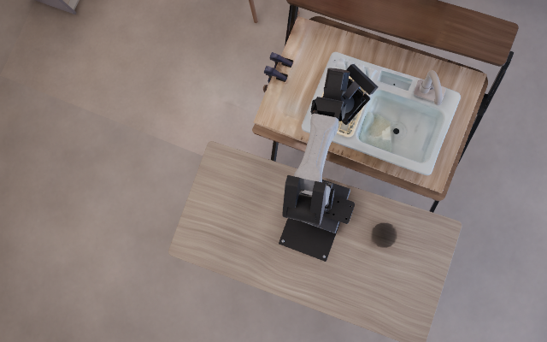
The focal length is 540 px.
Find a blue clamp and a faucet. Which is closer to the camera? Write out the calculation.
Blue clamp: pixel (285, 62), depth: about 172.9 cm
Faucet: pixel (432, 79), depth: about 141.4 cm
Depths: 141.4 < 172.9
Closer to the camera: faucet
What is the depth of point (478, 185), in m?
2.281
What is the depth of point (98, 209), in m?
2.527
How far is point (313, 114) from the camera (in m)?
1.301
